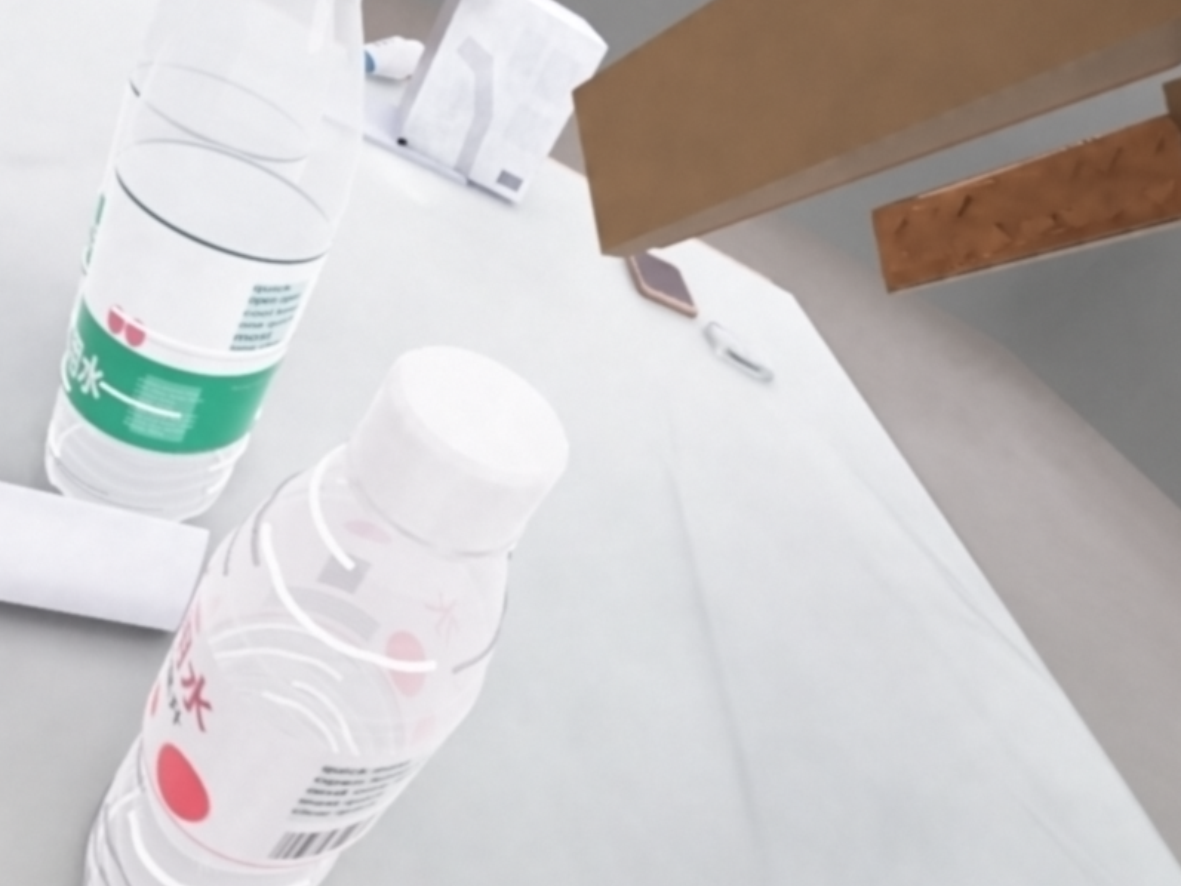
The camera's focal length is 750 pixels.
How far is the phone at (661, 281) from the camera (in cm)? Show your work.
Real span ≈ 8.0 cm
Edges: (627, 266), (693, 296)
Apparent span = √((693 - 627)² + (296 - 266)²) = 72 px
Distance from the camera = focal length · real span / apparent span = 750 · 8.0 / 72 = 83.3 cm
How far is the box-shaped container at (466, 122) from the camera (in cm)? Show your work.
Real span ≈ 15.7 cm
Edges: (427, 42), (565, 120)
Apparent span = √((565 - 427)² + (120 - 42)²) = 159 px
Distance from the camera = focal length · real span / apparent span = 750 · 15.7 / 159 = 74.1 cm
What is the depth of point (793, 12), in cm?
4.6
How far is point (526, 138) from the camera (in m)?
0.739
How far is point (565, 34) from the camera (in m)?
0.686
